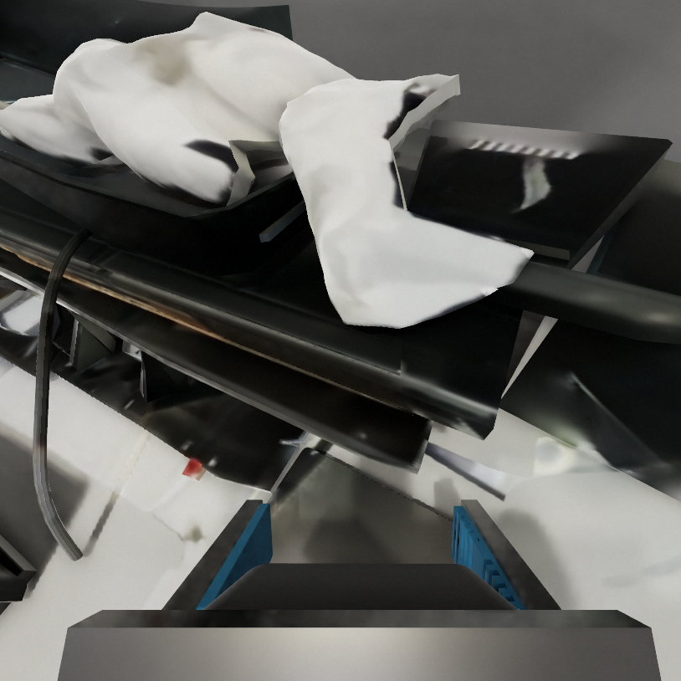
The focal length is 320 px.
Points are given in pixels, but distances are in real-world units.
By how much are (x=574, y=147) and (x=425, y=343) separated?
0.374 feet

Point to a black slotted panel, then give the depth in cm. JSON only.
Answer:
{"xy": [569, 204], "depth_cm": 12.7}

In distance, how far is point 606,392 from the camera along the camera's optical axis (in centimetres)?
12.8

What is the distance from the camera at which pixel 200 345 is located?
0.458ft

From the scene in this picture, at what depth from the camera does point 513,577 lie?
6.4 centimetres

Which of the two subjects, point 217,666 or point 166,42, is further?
point 166,42

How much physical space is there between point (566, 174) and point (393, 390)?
11.8cm

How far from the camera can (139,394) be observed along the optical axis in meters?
0.192

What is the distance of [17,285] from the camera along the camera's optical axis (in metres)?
0.220

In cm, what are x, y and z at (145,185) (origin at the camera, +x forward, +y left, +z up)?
(15.3, 7.9, 5.9)

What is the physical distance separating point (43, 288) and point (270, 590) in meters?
0.205

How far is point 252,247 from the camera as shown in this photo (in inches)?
4.87

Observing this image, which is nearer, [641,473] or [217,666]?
[217,666]

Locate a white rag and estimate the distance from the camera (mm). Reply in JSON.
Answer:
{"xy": [209, 119], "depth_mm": 137}

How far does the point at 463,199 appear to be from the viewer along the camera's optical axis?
0.141 meters

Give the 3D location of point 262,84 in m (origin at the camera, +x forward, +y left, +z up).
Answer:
(0.141, 0.027, 0.089)

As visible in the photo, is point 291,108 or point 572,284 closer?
point 572,284

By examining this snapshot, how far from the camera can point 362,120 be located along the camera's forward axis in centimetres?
13.0

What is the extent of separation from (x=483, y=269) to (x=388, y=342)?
0.136ft
